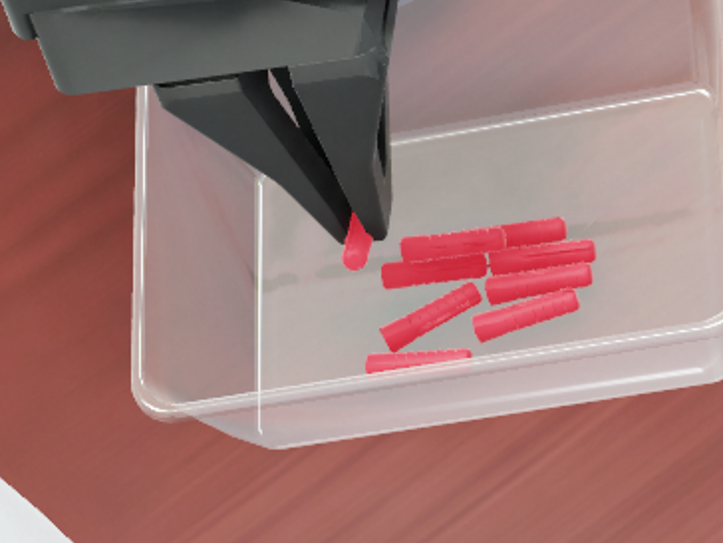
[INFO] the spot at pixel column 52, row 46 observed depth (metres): 0.706
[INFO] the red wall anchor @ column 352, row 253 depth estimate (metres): 0.760
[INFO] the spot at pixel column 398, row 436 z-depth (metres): 0.798
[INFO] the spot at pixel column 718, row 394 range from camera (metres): 0.778
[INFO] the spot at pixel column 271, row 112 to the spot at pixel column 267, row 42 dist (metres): 0.027
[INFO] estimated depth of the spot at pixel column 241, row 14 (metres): 0.700
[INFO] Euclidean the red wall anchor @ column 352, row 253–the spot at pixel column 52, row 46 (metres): 0.092
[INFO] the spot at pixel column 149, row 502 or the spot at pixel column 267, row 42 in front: spot at pixel column 267, row 42
